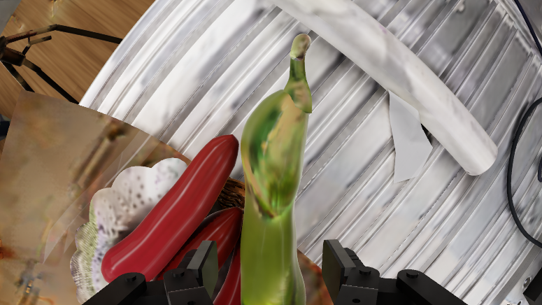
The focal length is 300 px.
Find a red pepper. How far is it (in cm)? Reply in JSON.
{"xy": [201, 194], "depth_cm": 19.7}
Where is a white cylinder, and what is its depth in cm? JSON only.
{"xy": [380, 63], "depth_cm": 20.5}
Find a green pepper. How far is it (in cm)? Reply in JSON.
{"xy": [261, 246], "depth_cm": 18.6}
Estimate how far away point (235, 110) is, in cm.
24.7
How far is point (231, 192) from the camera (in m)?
0.231
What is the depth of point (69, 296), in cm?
27.4
